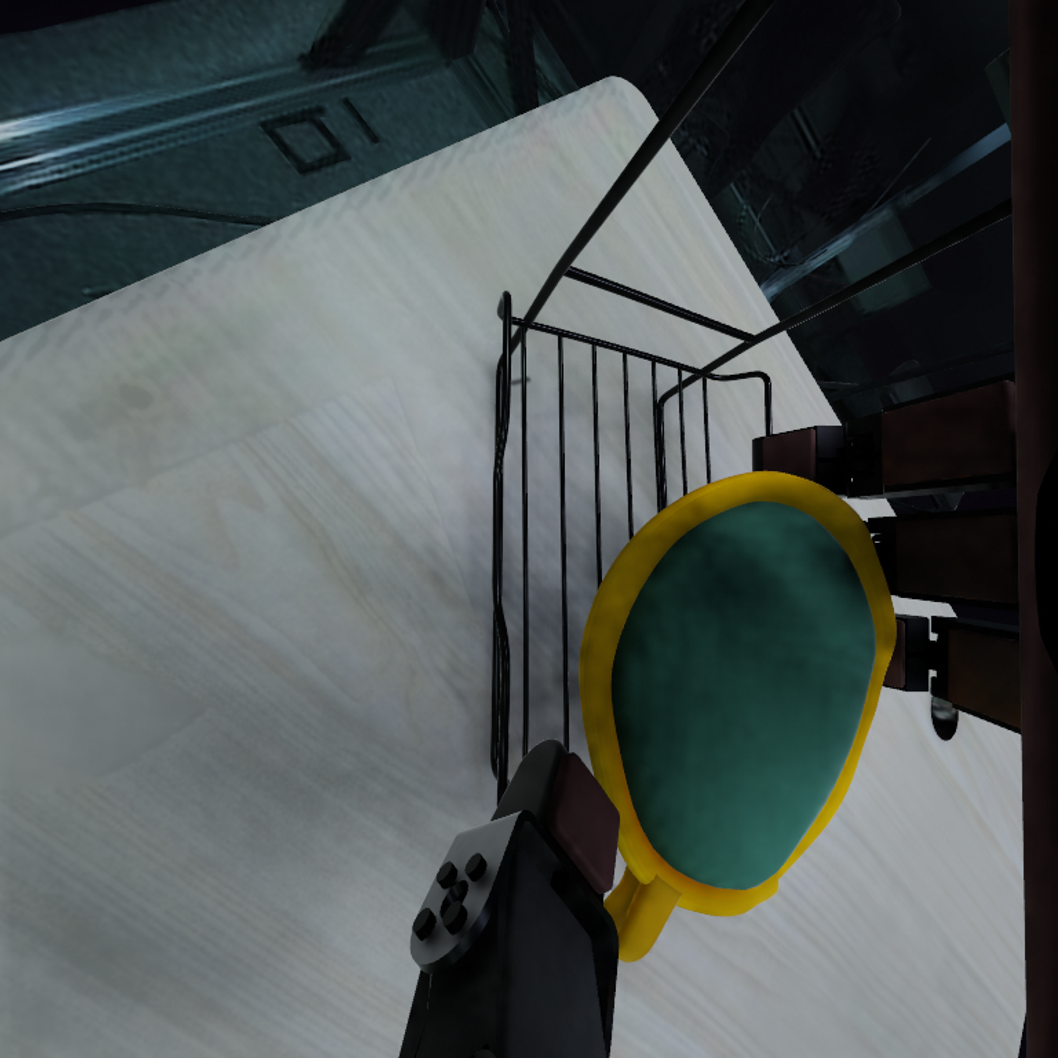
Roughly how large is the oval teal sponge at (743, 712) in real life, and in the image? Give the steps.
True size ~ 12.3 cm
Opposite edges: (717, 481), (765, 900)
Size in the image = sqrt((765 - 717)**2 + (900 - 481)**2) = 422 px
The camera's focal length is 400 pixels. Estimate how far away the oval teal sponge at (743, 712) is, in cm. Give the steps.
Distance = focal length * true size / size in the image = 400 * 12.3 / 422 = 11.7 cm
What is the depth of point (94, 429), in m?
0.138
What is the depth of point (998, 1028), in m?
0.336
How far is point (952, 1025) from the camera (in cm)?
31.0
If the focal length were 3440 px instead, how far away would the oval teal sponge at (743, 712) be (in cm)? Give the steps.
Distance = focal length * true size / size in the image = 3440 * 12.3 / 422 = 100.3 cm
